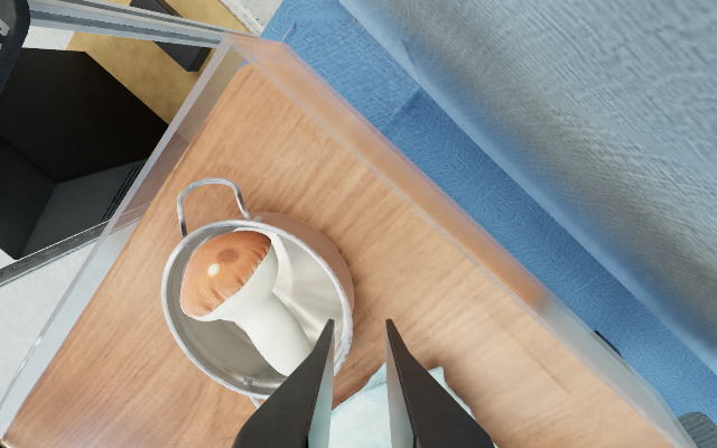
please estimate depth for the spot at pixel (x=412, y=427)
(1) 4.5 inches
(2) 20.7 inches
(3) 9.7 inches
1
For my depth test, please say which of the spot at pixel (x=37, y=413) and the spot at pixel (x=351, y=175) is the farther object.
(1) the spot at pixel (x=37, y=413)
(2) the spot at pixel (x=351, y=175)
1
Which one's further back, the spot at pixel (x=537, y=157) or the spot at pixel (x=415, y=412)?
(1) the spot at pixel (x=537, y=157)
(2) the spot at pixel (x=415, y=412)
1
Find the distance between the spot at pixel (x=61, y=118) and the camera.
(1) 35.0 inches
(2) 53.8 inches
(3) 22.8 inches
3
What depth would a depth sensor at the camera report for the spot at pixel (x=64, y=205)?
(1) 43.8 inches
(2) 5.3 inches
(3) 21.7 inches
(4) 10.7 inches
3
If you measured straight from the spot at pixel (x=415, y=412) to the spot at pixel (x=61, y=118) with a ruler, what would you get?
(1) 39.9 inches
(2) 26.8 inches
2
